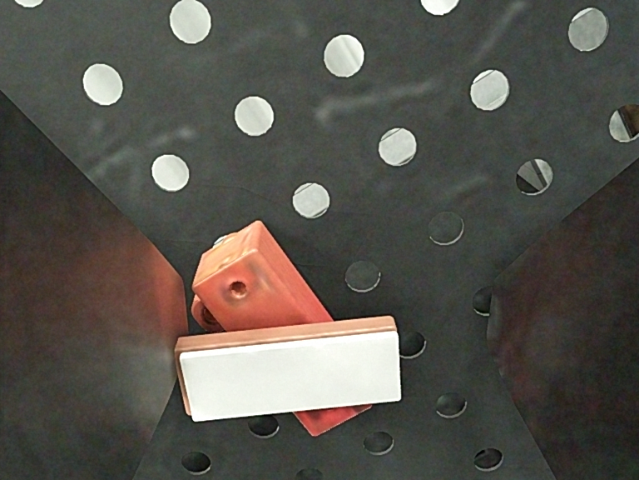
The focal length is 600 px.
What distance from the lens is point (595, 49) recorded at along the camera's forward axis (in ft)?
0.287

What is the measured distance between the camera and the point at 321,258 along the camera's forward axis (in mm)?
99

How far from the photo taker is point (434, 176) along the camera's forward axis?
9.4 cm

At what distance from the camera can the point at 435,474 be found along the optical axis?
0.390 feet

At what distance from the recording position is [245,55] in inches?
3.38

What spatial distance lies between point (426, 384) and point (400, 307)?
0.057 ft

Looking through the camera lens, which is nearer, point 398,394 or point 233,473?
point 398,394

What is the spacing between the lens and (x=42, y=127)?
89mm

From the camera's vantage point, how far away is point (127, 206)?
94 millimetres

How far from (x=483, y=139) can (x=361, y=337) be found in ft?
0.118

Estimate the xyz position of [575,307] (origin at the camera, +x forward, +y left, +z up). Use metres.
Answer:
(0.064, -0.027, -0.007)

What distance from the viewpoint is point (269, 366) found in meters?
0.085

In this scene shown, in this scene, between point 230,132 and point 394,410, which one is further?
point 394,410

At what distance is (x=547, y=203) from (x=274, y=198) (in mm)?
44

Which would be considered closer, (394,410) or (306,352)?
(306,352)

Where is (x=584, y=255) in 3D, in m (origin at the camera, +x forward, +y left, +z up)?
(0.062, -0.027, -0.002)

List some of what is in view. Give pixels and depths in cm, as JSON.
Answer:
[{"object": "red block", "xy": [348, 346], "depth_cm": 8.4}]
